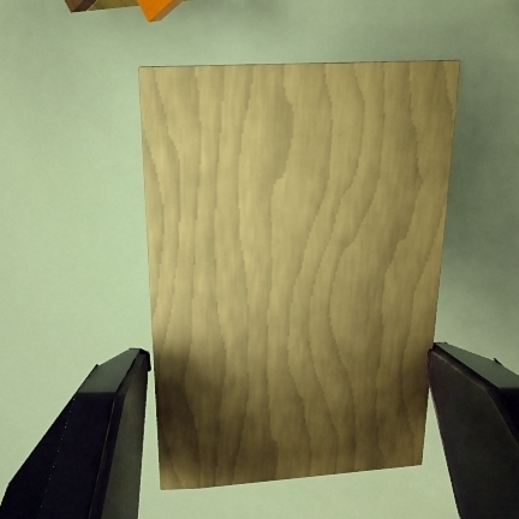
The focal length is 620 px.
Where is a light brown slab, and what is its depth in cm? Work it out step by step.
Position in the image: (254, 312)
Endpoints: (298, 63), (309, 476)
Span in pixels = √((309 − 298)² + (476 − 63)²) = 413 px
Physical span ≈ 7.9 cm
Depth = focal length × physical span / span in pixels = 620 × 7.9 / 413 = 11.9 cm
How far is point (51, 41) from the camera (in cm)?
34.7
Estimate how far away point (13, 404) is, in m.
0.534
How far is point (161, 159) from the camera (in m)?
0.103
